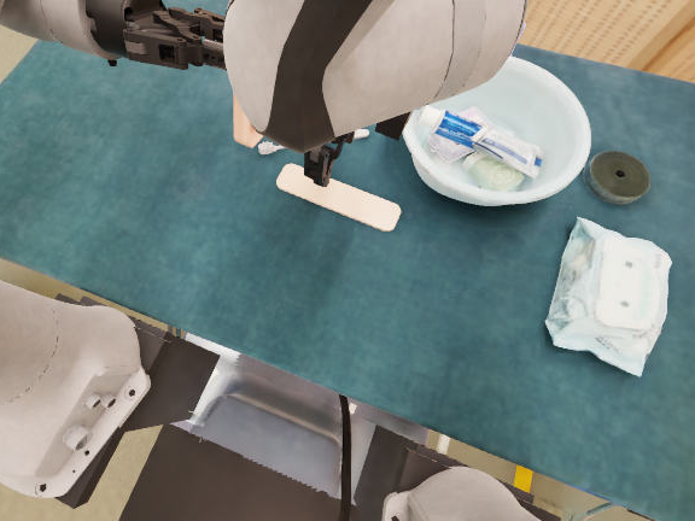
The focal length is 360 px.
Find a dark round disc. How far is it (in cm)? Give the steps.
Position in the image: (629, 182)
Endpoints: (594, 155), (637, 198)
Size in the image = √((637 − 594)² + (198 − 155)²) = 61 px
Physical size ≈ 8.8 cm
Depth = focal length × physical size ÷ size in the image = 360 × 8.8 ÷ 61 = 51.9 cm
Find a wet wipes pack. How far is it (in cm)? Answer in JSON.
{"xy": [623, 273], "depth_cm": 45.4}
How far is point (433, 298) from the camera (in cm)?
50.4
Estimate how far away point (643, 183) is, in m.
0.539
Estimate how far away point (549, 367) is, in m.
0.468
